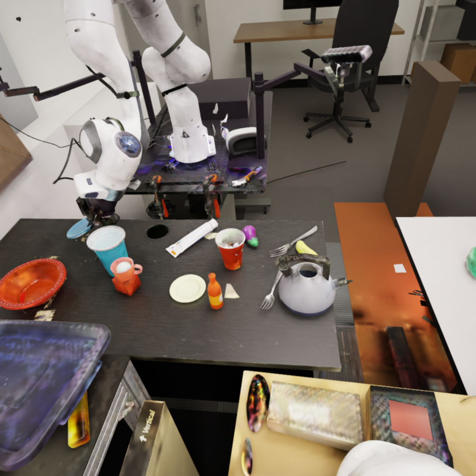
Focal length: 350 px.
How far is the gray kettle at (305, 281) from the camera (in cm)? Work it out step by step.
True size ≈ 17.2 cm
Edge pixels: (278, 257), (331, 305)
Size in the image = √((331 - 278)² + (305 - 257)²) = 72 px
Distance from the camera = focal length · true size / size in the image = 350 · 17.2 / 72 = 83.6 cm
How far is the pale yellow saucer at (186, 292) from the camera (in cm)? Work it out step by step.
True size ≈ 9.7 cm
Edge pixels: (170, 294), (205, 282)
Size in the image = √((205 - 170)² + (294 - 282)²) = 37 px
Distance from the camera = focal length · true size / size in the image = 350 · 9.7 / 37 = 91.8 cm
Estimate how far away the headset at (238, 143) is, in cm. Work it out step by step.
True size ≈ 10.6 cm
Edge pixels: (238, 128), (238, 154)
Size in the image = 154 - 128 = 26 px
Distance from the camera = focal length · true size / size in the image = 350 · 10.6 / 26 = 142.7 cm
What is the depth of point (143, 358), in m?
0.791
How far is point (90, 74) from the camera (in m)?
2.497
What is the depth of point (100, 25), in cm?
79.1
